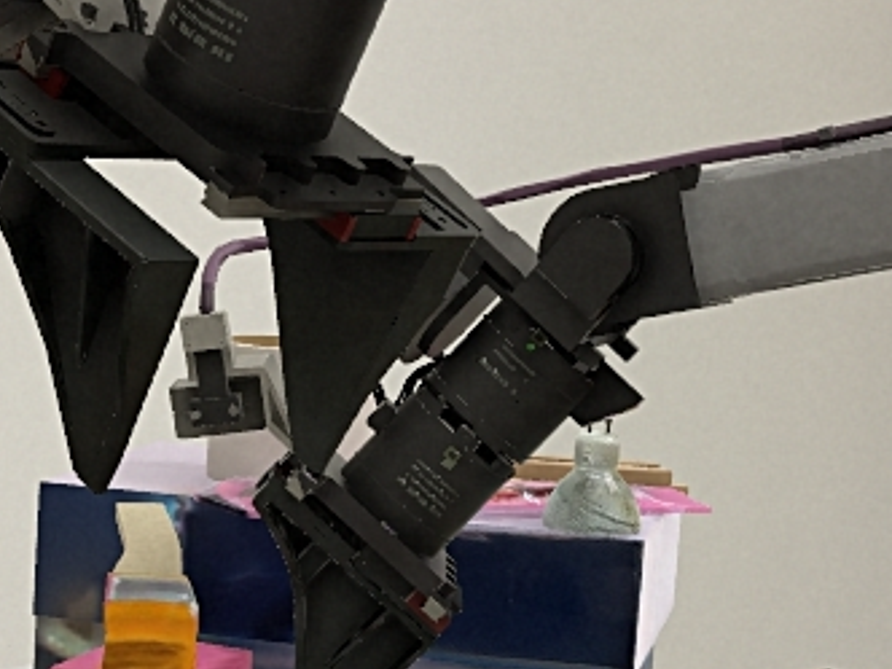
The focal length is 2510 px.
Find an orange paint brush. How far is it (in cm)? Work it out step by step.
Location: (159, 654)
Edges: (104, 602), (198, 605)
Apparent size = √((198 − 104)² + (605 − 602)²) = 94 px
Real size ≈ 4.2 cm
Distance from the camera = focal length × real size ÷ apparent size = 2510 × 4.2 ÷ 94 = 112.1 cm
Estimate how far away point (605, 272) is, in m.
1.028
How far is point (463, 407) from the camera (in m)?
1.074
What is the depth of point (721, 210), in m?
1.023
